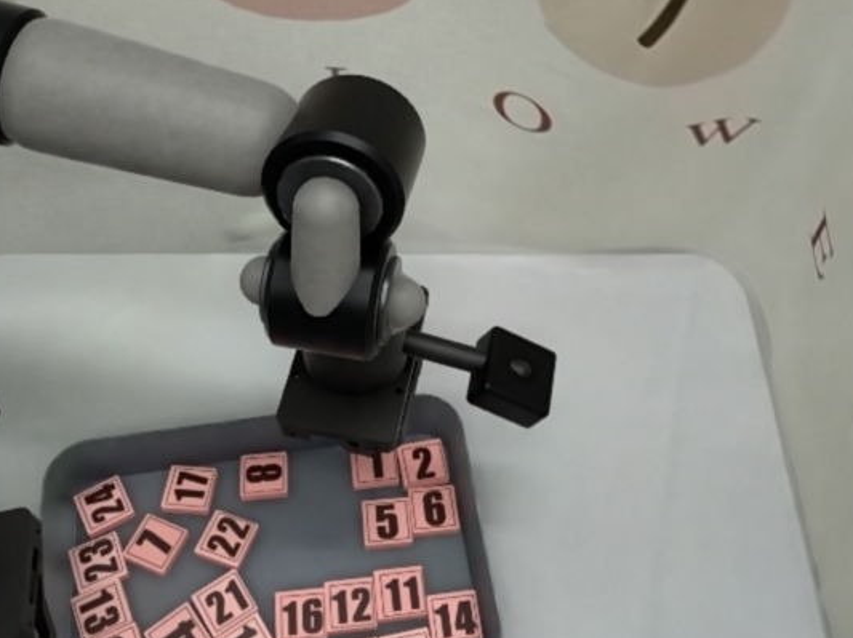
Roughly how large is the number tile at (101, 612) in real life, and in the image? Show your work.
Real size ≈ 3.0 cm
Edges: (91, 590), (111, 633)
Size in pixels = √((111 − 91)² + (633 − 590)²) = 47 px
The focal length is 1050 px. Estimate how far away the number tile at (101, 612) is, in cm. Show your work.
Distance = focal length × real size / size in pixels = 1050 × 3.0 / 47 = 67.0 cm
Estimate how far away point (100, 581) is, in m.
0.65
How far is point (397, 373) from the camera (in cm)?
56.9
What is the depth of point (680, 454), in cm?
71.9
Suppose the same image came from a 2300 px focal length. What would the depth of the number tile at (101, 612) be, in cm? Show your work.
Distance = focal length × real size / size in pixels = 2300 × 3.0 / 47 = 146.8 cm
